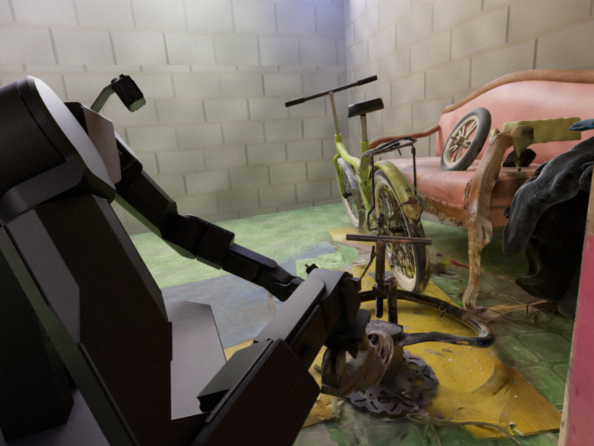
A straight line from the brown power cord at column 502, row 428 to the rusty metal contraption at column 394, row 371 would be 263 millimeters long.
Seen from the camera, the large curved dark tube at column 485, row 334 lies at a depth of 930 millimeters.
A straight line from the spot at pixel column 577, row 290 to the large curved dark tube at column 485, row 334 would be 383 millimeters long.
Along the camera's viewing axis, the green bicycle at column 412, row 226 is 1140 millimeters out.
The z-distance from the camera to the brown power cord at column 502, row 428 is 744 millimeters.
Taking the rusty metal contraption at column 394, row 371 as the reference, the spot at pixel column 351, row 109 is farther away by 445 millimeters.
